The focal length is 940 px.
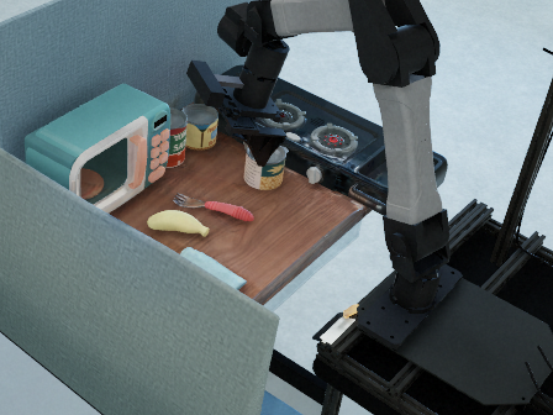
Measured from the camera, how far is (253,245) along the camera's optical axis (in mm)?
1465

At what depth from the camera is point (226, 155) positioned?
1641mm

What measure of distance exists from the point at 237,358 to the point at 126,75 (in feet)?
1.905

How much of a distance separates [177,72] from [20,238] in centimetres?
45.6

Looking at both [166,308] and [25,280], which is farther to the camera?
[25,280]

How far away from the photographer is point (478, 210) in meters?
1.602

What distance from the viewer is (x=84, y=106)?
144.8 cm

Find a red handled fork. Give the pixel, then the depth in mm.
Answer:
(211, 205), 1508 mm

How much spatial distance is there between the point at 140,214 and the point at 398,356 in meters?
0.462

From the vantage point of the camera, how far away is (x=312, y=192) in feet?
5.204

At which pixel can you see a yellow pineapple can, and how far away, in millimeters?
(201, 138), 1627 millimeters

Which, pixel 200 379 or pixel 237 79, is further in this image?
pixel 237 79

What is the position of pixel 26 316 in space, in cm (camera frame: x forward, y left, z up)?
(146.7, 39.0, -17.0)

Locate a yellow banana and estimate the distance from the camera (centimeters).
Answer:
[168, 220], 145.0 centimeters

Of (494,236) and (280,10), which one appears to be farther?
(494,236)

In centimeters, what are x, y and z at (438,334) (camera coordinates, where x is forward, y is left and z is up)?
(133.7, -23.3, -18.1)

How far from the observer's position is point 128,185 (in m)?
1.491

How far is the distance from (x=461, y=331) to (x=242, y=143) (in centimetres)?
54.6

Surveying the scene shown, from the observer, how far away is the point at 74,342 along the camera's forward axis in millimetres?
1415

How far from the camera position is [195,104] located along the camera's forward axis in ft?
5.426
